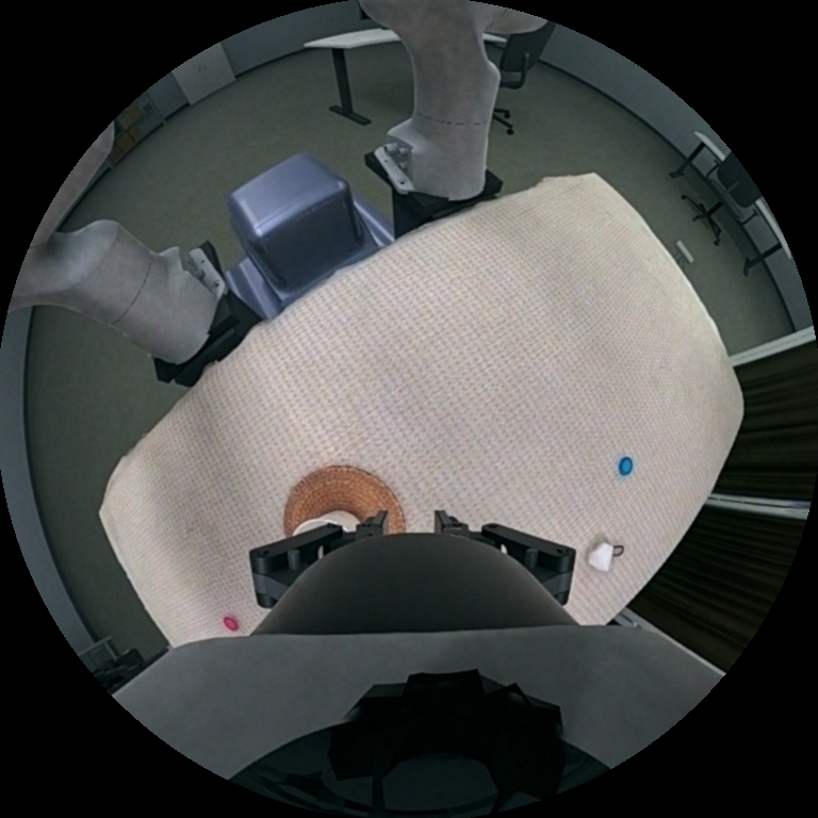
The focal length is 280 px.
The lateral offset of the point at (x=251, y=593) from the gripper fingertips is 0.232 meters to the left.
The along-axis distance from the fingertips to the point at (x=446, y=333) works out to 0.158 meters.
In this image, the point at (x=262, y=410) sits on the gripper's left.
The approach-axis offset between the TCP and the point at (x=262, y=410) is 0.156 meters.
The lateral move that lines the hand up with the point at (x=446, y=333) is 0.047 meters to the right.
